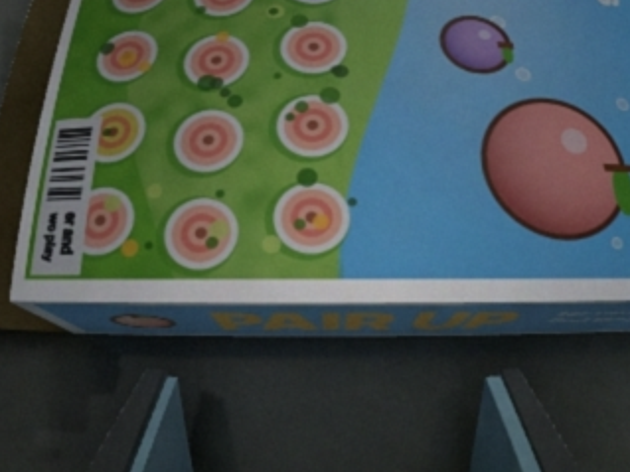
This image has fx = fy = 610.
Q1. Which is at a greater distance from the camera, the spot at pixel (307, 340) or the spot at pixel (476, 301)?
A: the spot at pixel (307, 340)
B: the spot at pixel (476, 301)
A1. A

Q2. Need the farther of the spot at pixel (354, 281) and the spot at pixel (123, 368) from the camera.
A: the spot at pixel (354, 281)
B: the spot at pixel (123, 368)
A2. B

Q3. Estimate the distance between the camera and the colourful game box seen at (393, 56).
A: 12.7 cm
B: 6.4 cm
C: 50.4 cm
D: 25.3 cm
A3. A

